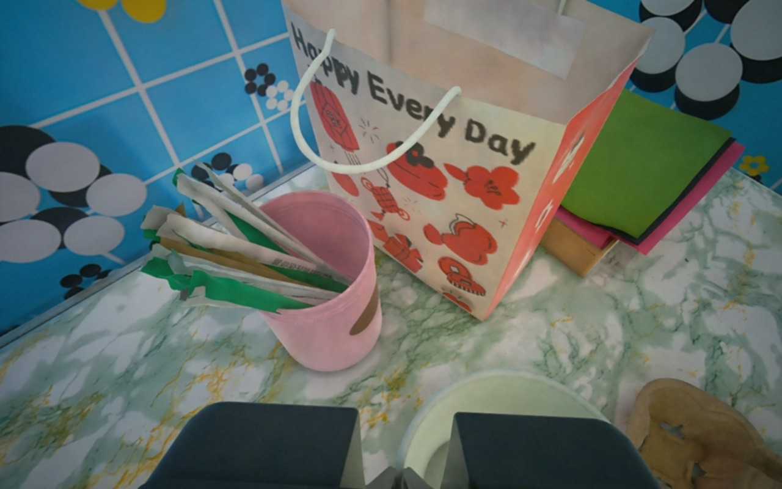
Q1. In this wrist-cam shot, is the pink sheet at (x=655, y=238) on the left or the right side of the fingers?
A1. Looks like right.

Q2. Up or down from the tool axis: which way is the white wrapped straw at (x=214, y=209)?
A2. Shift up.

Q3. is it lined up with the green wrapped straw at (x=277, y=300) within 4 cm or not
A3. No.

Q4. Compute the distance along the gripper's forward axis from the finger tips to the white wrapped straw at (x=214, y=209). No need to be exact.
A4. That'd be 14 cm.

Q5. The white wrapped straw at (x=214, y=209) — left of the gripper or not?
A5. Yes.

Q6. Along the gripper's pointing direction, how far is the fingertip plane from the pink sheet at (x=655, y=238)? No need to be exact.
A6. 28 cm.

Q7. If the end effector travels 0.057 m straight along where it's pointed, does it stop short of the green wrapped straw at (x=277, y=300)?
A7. Yes.

